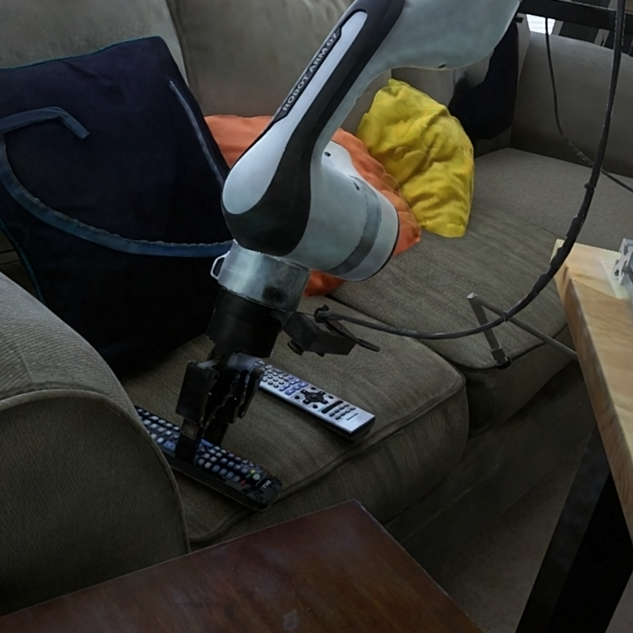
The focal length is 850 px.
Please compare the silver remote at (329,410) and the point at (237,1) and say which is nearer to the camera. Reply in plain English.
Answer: I'd say the silver remote at (329,410).
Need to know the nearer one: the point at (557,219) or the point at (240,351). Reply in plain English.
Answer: The point at (240,351) is closer to the camera.
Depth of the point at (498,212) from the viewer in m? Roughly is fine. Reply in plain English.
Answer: It's roughly 1.7 m from the lens.
